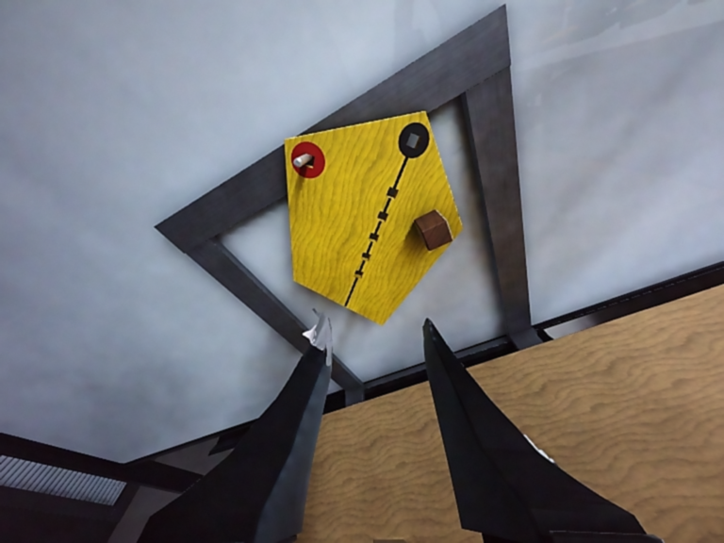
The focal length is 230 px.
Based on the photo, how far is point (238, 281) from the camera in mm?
234

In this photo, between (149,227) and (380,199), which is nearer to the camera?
(380,199)

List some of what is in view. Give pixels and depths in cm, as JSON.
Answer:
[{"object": "yellow pentagonal board", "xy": [350, 194], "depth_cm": 17.9}]

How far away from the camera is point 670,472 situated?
164mm

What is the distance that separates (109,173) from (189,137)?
0.074 m

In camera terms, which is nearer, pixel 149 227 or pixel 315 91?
pixel 315 91

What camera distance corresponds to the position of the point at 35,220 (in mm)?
197

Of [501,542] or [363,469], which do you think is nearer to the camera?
[501,542]

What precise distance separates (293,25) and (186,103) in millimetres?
88

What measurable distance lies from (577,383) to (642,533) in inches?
9.10

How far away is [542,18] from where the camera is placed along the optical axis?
0.482ft

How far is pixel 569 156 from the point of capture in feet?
0.646

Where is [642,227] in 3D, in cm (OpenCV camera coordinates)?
(29.5, -4.6, 24.3)

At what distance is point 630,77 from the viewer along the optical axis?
168 mm

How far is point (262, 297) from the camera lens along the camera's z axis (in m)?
0.249

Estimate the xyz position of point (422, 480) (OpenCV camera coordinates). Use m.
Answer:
(0.059, 0.202, 0.224)

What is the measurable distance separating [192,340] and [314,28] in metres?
0.340

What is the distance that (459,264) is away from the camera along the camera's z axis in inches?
10.04
